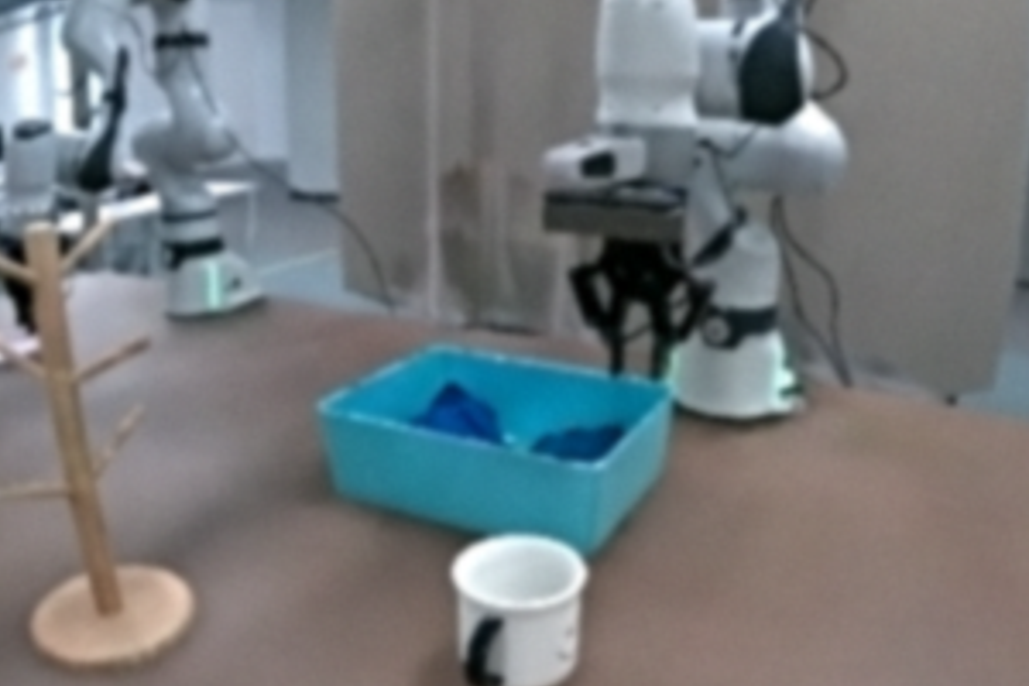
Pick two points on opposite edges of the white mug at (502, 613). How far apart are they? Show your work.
True size ≈ 8.4 cm
Edges: (460, 613), (578, 613)
Size in the image = 578 − 460 = 118 px
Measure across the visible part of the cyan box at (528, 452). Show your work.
True size ≈ 35.6 cm
Edges: (323, 419), (658, 474)
Size in the image = √((658 − 323)² + (474 − 419)²) = 339 px
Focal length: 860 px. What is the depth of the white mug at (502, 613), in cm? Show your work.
Distance = focal length × true size / size in the image = 860 × 8.4 / 118 = 61.2 cm
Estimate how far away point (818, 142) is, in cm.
93.1
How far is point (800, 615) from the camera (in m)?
0.693
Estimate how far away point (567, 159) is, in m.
0.676
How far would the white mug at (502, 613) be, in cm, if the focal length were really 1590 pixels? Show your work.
Distance = focal length × true size / size in the image = 1590 × 8.4 / 118 = 113.2 cm
